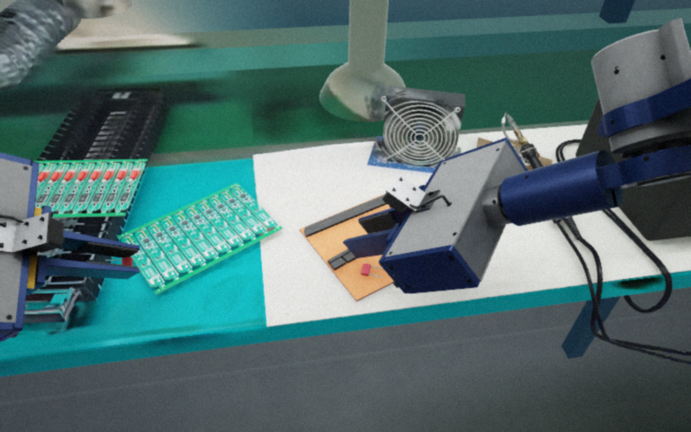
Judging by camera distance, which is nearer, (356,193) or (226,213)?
(226,213)

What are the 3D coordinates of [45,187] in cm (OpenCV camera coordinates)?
(-38.9, -3.7, 63.9)

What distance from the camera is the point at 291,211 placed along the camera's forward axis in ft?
2.17

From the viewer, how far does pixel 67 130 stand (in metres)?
0.74

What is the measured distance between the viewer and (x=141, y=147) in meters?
0.71

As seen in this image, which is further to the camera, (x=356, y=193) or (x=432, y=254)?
(x=356, y=193)

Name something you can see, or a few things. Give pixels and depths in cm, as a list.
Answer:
- green circuit board panel (73, 170): 66.6 cm
- square fan (432, 137): 71.1 cm

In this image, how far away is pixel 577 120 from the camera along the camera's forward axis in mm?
851

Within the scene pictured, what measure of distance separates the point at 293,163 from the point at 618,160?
1.479 ft

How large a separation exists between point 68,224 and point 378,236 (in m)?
0.40

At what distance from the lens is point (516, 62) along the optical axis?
1009 millimetres

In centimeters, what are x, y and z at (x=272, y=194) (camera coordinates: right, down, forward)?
(-10.2, -2.9, 68.4)

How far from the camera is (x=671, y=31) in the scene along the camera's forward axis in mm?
310

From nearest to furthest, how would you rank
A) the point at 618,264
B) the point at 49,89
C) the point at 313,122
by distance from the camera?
1. the point at 618,264
2. the point at 313,122
3. the point at 49,89

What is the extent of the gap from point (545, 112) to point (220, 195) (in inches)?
22.76

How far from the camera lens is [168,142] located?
78.2 centimetres

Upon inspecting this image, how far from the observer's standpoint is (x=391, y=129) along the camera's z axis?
0.72 meters

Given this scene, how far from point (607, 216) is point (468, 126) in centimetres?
26.9
